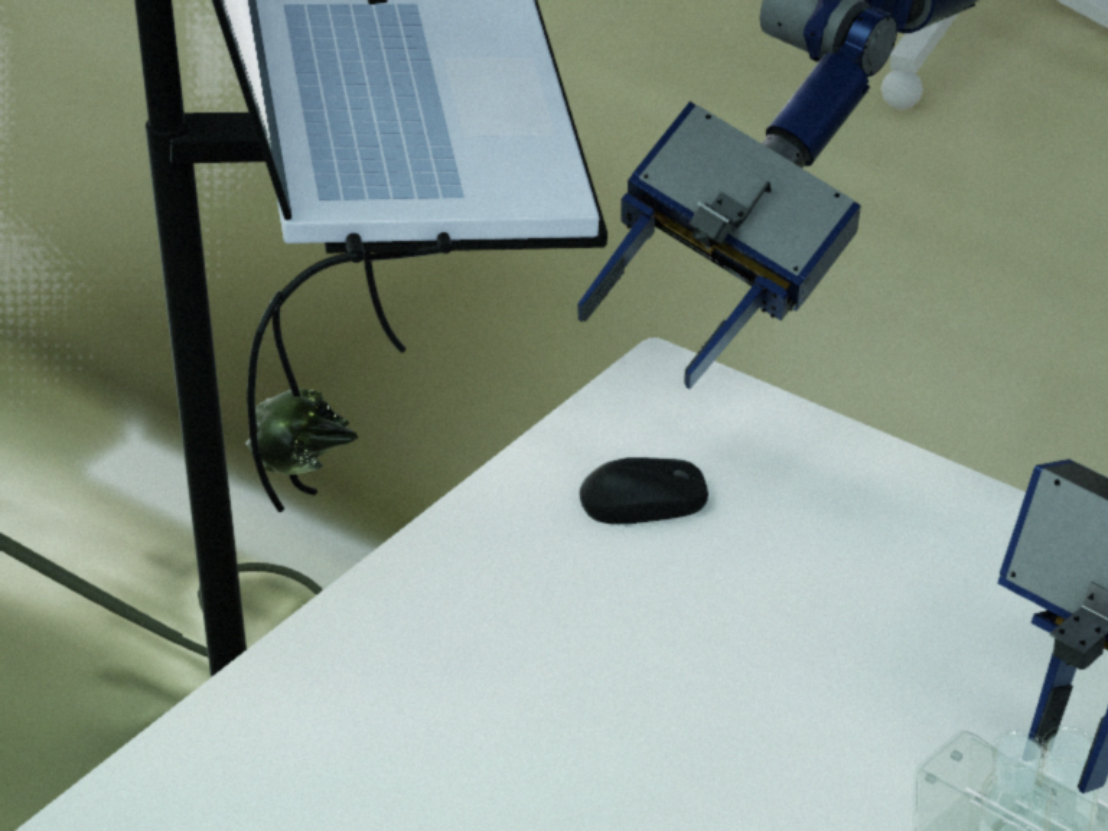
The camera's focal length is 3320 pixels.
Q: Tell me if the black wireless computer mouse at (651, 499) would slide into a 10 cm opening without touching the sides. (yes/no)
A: Yes.
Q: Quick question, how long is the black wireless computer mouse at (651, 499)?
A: 10 cm.
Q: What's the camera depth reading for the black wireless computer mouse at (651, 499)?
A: 246 cm.
